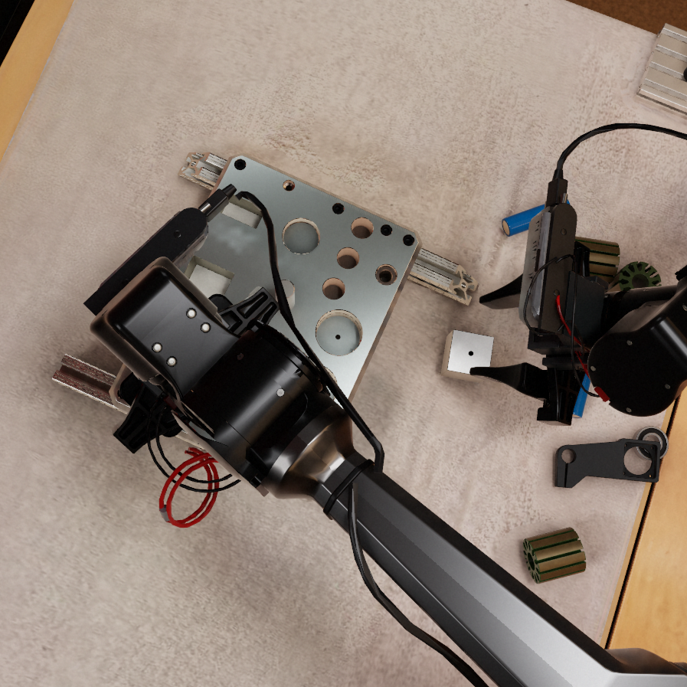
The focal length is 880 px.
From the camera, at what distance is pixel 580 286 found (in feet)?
2.05

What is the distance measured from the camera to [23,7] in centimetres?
157.1

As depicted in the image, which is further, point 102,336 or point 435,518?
point 102,336

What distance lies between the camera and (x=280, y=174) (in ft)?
2.56

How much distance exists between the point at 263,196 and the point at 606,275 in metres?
0.32

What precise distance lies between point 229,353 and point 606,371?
26.6cm

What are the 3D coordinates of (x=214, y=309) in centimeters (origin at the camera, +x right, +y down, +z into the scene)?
(-7.5, -2.0, 52.0)

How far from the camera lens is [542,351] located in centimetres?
65.8

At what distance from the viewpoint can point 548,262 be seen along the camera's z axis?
1.998ft

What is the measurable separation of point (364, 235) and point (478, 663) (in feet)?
1.51

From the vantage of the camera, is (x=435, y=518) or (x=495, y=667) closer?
(x=495, y=667)

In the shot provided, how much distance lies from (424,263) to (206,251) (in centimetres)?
20.1

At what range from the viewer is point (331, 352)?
0.77m

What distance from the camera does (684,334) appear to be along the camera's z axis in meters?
0.55

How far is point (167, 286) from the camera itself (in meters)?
0.48

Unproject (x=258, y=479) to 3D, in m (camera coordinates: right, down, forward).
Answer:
(-0.042, 0.067, 0.437)

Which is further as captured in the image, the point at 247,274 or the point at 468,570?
the point at 247,274
